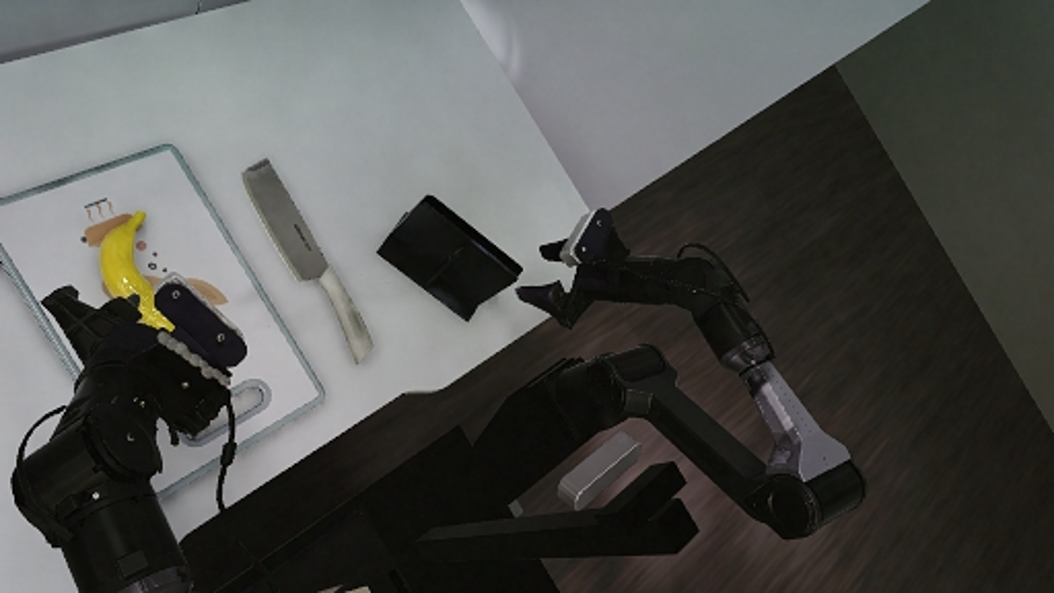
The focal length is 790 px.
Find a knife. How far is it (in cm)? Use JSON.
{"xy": [295, 235], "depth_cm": 101.2}
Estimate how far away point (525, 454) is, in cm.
109.3
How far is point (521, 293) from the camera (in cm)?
98.2
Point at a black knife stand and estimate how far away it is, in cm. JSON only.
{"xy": [431, 225], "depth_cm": 101.2}
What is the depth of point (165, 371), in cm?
57.5
